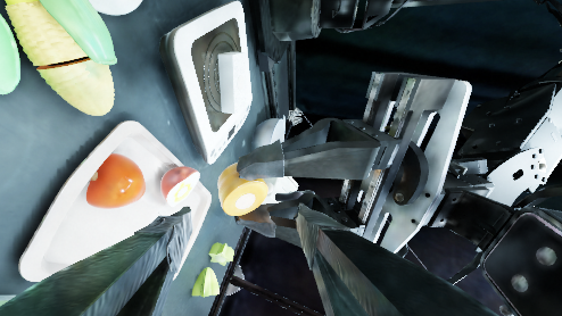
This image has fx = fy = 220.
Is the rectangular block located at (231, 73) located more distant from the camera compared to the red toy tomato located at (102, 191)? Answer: yep
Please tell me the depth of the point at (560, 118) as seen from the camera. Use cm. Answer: about 23.6 cm
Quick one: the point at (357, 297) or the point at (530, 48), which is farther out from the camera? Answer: the point at (530, 48)
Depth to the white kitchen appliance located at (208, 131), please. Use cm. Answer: about 27.5 cm
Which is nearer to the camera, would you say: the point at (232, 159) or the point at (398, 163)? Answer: the point at (398, 163)
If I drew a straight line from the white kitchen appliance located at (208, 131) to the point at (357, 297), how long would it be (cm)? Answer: about 25.4 cm
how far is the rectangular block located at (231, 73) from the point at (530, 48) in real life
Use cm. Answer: about 63.0 cm
